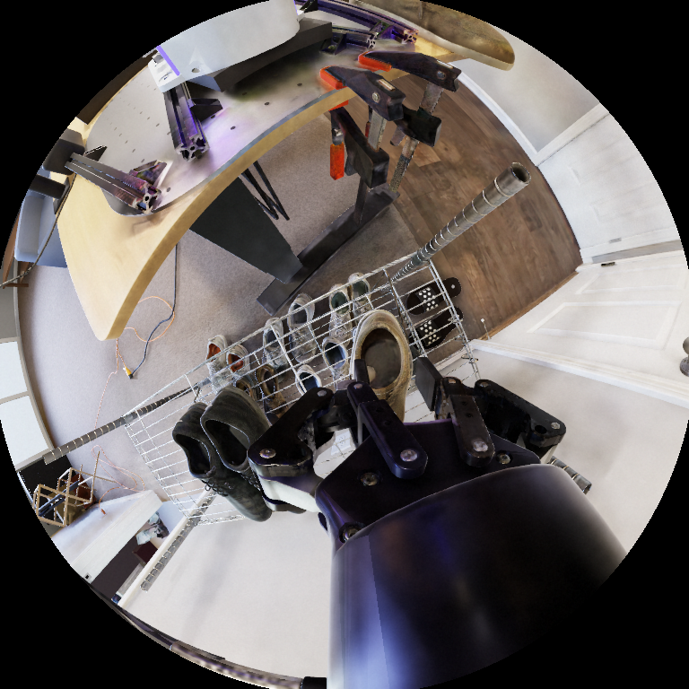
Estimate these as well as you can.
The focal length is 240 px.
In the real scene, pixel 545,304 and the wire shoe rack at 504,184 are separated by 44.5 inches, point to point.
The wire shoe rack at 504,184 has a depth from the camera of 5.8 inches.
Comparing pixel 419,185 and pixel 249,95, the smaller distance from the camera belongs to pixel 249,95.
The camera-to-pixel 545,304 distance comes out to 35.2 inches.
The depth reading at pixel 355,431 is 4.7 inches.
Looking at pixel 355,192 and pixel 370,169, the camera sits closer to pixel 370,169.
